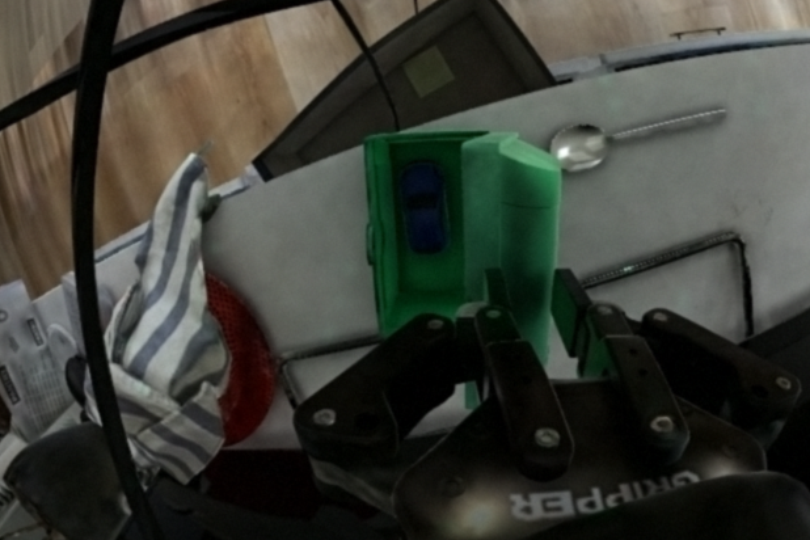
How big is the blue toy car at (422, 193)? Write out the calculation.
Real span ~ 6.9 cm
Endpoints: (419, 160), (430, 253)
Apparent span = sqrt((430 - 419)**2 + (253 - 160)**2) = 94 px
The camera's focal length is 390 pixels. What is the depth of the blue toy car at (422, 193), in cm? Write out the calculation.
Depth = focal length * real span / apparent span = 390 * 6.9 / 94 = 28.6 cm
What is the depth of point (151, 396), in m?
0.250
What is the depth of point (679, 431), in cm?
6.3
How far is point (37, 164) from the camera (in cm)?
93.5
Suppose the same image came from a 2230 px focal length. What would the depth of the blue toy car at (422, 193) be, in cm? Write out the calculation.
Depth = focal length * real span / apparent span = 2230 * 6.9 / 94 = 163.7 cm
